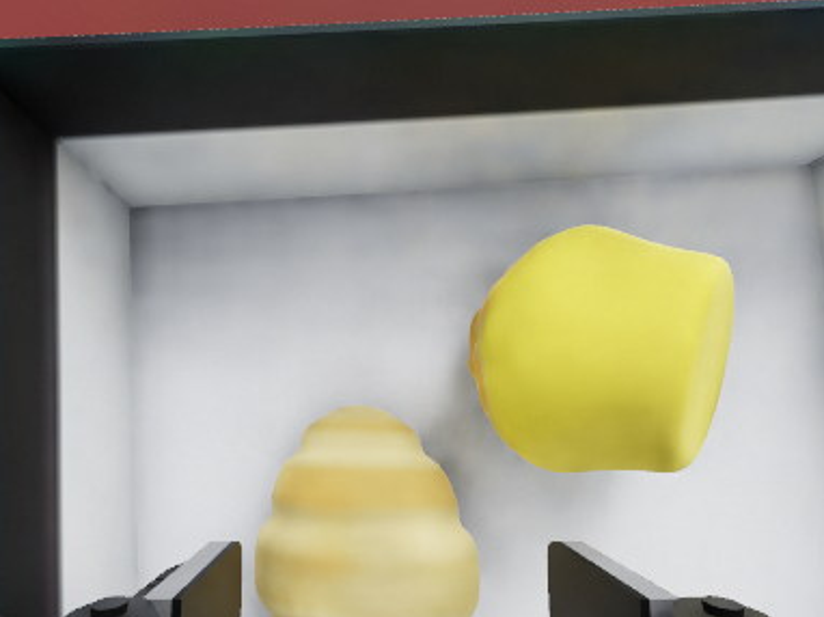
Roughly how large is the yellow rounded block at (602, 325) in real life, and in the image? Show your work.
Physical size ~ 6.0 cm
Endpoints: (573, 472), (621, 231)
Apparent size = sqrt((621 - 573)**2 + (472 - 231)**2) = 246 px
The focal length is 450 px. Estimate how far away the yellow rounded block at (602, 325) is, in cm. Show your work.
Distance = focal length * physical size / apparent size = 450 * 6.0 / 246 = 11.0 cm
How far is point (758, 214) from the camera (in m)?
0.16
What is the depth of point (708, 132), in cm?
13.9
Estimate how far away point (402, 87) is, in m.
0.11
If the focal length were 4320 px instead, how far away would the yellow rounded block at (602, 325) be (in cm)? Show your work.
Distance = focal length * physical size / apparent size = 4320 * 6.0 / 246 = 105.4 cm
